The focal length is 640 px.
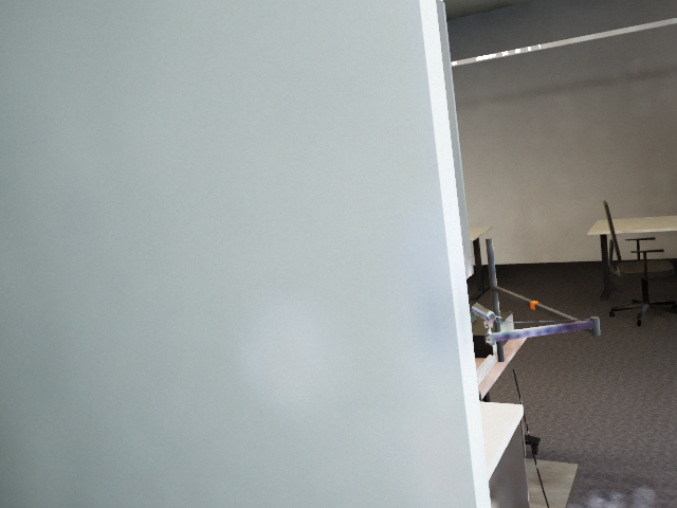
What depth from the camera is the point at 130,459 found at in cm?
257.1

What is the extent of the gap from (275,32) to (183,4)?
1.149 ft

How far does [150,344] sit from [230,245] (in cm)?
57.0

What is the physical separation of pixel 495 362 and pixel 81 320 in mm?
2026

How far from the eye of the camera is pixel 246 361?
217.0cm

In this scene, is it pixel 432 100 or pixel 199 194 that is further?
pixel 199 194

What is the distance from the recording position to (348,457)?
80.85 inches

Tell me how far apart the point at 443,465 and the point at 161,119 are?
55.65 inches

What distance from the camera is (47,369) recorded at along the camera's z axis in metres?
2.71

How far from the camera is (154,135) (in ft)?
7.06

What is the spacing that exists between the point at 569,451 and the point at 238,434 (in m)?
2.38

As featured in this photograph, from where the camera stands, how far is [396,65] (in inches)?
67.05

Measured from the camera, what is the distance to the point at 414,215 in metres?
1.77

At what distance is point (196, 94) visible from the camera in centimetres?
203.4

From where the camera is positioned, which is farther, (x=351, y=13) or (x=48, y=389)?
(x=48, y=389)

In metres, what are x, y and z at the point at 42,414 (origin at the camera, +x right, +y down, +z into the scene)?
(-1.284, 0.696, 2.787)

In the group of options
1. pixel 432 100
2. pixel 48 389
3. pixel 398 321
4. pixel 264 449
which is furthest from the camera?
pixel 48 389

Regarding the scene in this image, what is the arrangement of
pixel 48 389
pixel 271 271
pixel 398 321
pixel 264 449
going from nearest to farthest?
pixel 398 321 → pixel 271 271 → pixel 264 449 → pixel 48 389

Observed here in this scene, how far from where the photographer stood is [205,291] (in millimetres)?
2191

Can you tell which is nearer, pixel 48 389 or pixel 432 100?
pixel 432 100

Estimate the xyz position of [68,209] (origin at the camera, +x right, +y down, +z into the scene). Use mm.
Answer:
(-1024, -170, 2431)

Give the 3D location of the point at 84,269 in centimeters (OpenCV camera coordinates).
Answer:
(-97.5, 5.9, 246.1)

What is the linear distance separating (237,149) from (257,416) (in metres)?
0.90
